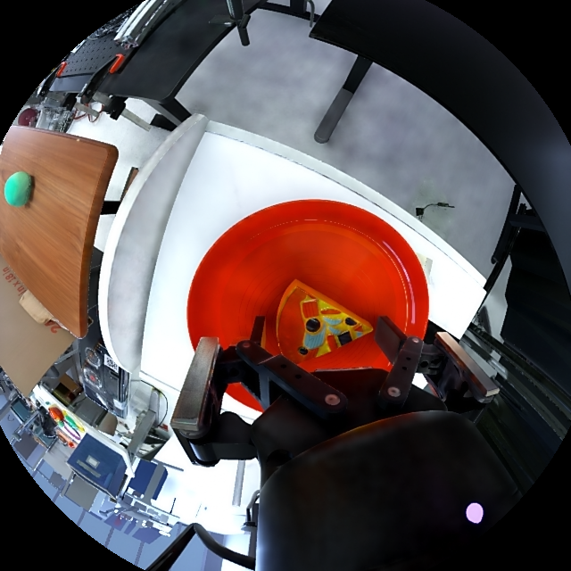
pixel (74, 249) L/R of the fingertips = Left
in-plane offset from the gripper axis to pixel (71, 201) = 0.355 m to the left, 0.141 m up
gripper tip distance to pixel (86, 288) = 0.380 m
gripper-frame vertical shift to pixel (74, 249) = 0.064 m up
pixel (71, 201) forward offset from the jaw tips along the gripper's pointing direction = 0.080 m
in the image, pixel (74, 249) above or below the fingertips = Above
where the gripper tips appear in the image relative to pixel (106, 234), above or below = Below
